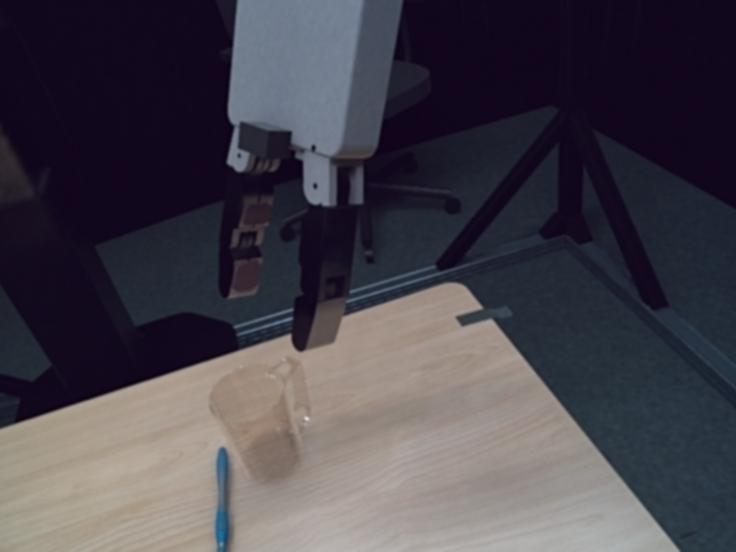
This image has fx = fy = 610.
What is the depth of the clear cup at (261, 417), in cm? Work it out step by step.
True span: about 12.2 cm
Opposite edges: (251, 364), (275, 482)
Span in the image = sqrt((275 - 251)^2 + (482 - 364)^2) = 120 px
Depth = focal length * true span / span in the image = 610 * 12.2 / 120 = 62.0 cm
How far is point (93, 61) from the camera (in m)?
2.21
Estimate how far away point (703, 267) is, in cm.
161.8
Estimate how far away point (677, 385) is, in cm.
134.7
